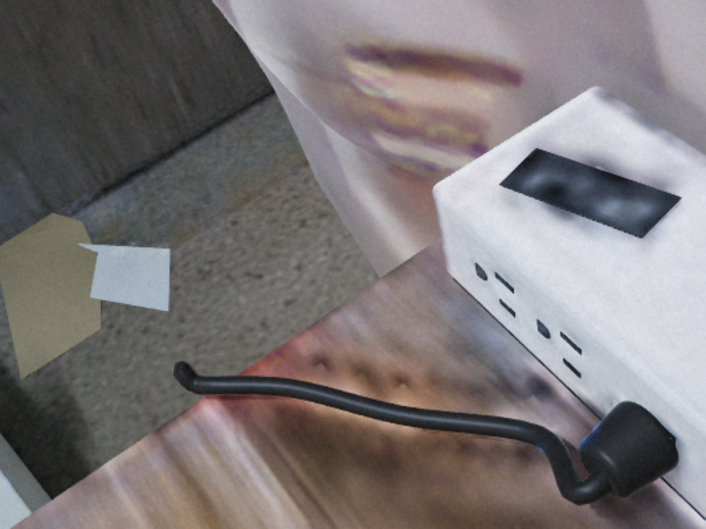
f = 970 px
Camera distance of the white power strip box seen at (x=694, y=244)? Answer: 27.2 centimeters
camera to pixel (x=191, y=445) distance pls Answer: 32.2 centimeters
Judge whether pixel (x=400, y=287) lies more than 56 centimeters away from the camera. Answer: no
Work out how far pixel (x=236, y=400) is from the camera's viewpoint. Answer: 32.9 centimeters
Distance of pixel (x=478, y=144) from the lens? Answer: 40.3 centimeters
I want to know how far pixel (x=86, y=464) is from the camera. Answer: 138.4 centimeters
